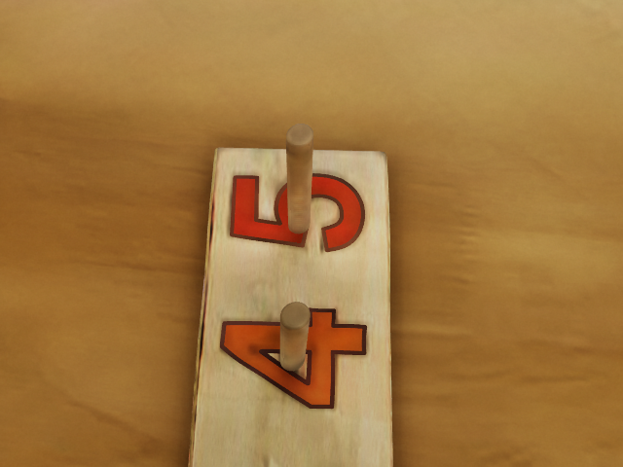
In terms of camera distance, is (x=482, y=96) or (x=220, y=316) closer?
(x=220, y=316)

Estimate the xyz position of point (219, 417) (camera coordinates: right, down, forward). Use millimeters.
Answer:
(-25, 50, 198)

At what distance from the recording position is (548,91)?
25.3 cm

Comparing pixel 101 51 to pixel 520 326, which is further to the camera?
pixel 101 51

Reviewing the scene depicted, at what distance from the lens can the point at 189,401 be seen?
211mm

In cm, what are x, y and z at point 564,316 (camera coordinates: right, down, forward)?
(7.7, 2.5, 22.2)

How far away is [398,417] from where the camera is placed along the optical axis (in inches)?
8.26

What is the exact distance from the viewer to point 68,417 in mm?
209

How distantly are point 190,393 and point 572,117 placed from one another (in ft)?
0.513

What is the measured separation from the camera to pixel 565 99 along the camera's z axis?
252 millimetres

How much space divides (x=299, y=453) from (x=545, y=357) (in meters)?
0.079

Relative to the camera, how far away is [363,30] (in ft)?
0.862

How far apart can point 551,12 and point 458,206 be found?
0.088 metres

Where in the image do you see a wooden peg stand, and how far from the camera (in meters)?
(265, 290), 0.212 meters

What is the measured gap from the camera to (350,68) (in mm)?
256

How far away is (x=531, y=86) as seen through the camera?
254mm

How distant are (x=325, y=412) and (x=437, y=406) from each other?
0.115ft

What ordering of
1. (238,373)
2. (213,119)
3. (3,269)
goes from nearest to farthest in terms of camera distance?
(238,373), (3,269), (213,119)
